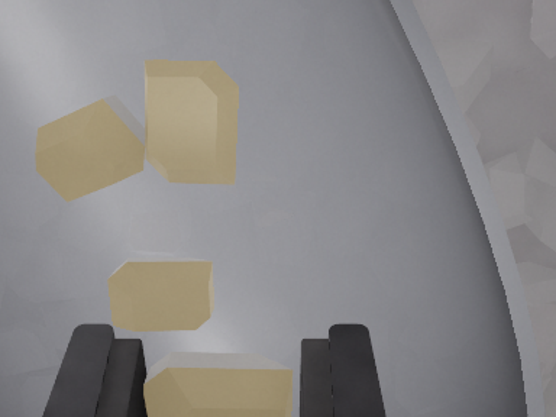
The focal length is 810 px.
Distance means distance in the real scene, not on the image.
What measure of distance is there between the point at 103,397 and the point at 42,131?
1.78 inches

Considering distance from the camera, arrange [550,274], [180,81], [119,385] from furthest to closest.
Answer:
[550,274], [180,81], [119,385]

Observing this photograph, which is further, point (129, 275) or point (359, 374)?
point (129, 275)

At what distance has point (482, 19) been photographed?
113 millimetres

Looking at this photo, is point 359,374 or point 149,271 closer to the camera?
point 359,374

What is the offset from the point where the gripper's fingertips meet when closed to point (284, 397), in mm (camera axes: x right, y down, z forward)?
(7, 0, -5)

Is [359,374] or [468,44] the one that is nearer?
[359,374]

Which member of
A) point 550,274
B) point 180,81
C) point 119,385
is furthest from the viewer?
point 550,274

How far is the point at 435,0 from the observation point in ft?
0.374

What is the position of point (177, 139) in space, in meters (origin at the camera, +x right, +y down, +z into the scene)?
(-0.013, -0.009, 0.108)

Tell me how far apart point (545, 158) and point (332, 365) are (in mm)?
53

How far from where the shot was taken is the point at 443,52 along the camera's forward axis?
0.115 meters

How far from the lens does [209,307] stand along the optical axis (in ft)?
0.394

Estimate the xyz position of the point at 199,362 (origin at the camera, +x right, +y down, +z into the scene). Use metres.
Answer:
(-0.009, 0.017, 0.090)

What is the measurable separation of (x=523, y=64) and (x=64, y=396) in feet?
0.247

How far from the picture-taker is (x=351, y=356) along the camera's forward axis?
0.279ft

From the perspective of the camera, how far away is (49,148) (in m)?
0.109

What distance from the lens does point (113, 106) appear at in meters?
0.109

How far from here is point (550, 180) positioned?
117mm

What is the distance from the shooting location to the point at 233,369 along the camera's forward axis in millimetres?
89

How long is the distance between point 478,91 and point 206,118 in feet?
0.130

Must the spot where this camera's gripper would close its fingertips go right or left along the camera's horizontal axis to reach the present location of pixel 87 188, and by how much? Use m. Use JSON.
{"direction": "left", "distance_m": 0.020}

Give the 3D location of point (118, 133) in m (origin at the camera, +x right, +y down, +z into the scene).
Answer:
(-0.022, -0.010, 0.109)

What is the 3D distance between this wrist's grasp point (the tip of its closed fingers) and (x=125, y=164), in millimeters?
35

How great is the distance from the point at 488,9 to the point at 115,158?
56mm
